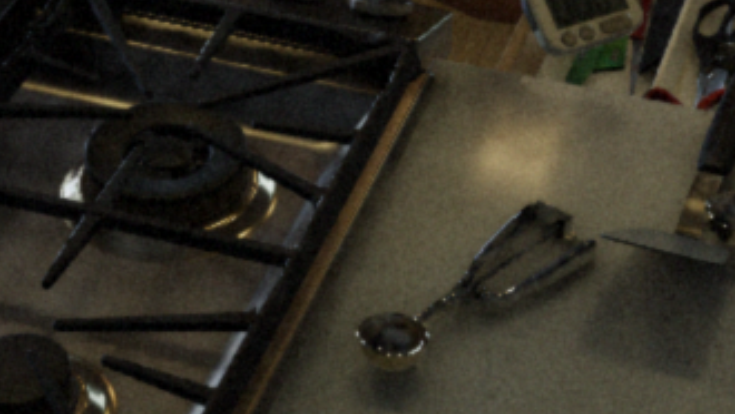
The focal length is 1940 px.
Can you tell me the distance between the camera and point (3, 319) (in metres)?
1.305

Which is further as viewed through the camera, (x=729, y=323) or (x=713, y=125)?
(x=713, y=125)

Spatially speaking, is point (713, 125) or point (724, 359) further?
point (713, 125)

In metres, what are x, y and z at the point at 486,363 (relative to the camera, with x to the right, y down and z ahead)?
(0.076, 0.100, 1.233)

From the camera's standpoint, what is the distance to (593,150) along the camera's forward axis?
140.4 cm

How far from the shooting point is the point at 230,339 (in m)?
1.291

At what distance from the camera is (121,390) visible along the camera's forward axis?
1.254 metres

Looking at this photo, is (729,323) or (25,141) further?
(25,141)

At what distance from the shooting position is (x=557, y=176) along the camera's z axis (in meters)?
1.380

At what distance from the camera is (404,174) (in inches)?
54.38

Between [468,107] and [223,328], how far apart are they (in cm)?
33.2

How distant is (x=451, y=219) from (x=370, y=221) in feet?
0.182

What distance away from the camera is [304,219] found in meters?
1.384

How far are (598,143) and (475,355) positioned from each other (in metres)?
0.242

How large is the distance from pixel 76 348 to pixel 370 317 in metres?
0.204

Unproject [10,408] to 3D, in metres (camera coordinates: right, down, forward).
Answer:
(-0.217, 0.122, 1.189)

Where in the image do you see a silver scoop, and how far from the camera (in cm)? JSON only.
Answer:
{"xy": [390, 334], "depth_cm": 123.1}

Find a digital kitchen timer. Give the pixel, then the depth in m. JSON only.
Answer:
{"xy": [600, 5], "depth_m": 1.385}

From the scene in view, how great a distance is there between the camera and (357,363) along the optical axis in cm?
123.3
